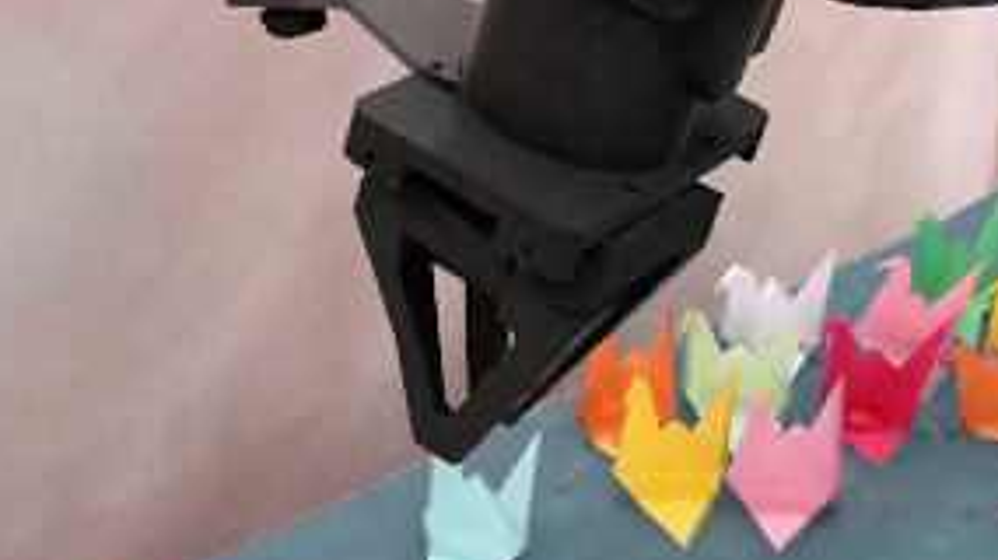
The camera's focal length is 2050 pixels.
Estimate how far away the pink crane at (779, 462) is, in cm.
66.5
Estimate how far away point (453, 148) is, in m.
0.467
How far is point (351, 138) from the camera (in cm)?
47.5
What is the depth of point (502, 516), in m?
0.635
